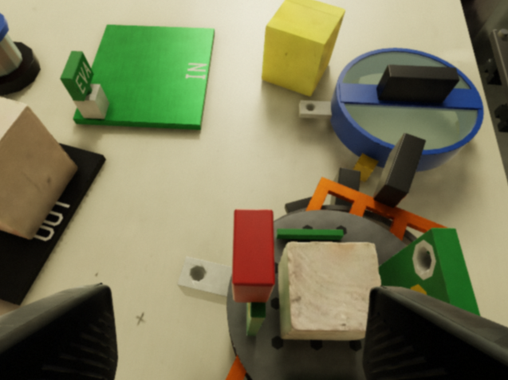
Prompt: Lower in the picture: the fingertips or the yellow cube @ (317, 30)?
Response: the fingertips

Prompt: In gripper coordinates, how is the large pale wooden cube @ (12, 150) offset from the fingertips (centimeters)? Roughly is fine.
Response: left: 16, up: 4, forward: 17

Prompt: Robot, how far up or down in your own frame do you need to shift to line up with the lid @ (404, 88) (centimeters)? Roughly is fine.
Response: up: 9

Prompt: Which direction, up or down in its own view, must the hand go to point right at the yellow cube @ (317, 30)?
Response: up

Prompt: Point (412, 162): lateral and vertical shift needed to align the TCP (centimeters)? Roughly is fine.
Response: right: 10, up: 3

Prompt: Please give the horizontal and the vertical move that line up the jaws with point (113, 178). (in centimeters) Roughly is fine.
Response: left: 12, up: 1

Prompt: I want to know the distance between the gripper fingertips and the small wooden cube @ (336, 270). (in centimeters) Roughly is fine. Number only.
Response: 8

